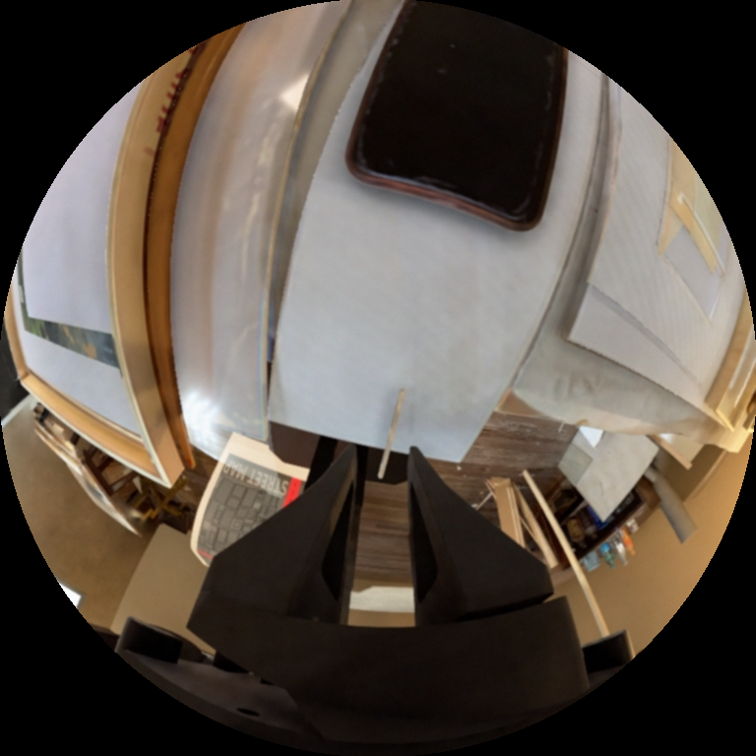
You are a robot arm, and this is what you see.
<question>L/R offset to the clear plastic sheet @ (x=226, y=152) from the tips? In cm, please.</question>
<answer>left: 6 cm</answer>
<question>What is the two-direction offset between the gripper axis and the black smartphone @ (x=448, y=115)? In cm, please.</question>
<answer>right: 2 cm, up: 13 cm</answer>
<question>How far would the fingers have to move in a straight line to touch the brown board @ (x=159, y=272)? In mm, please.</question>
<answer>~132 mm</answer>
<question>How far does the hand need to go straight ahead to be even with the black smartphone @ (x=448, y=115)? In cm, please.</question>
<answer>~1 cm</answer>
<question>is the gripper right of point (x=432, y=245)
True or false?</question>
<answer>false</answer>
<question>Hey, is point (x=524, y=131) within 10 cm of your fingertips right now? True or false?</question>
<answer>false</answer>
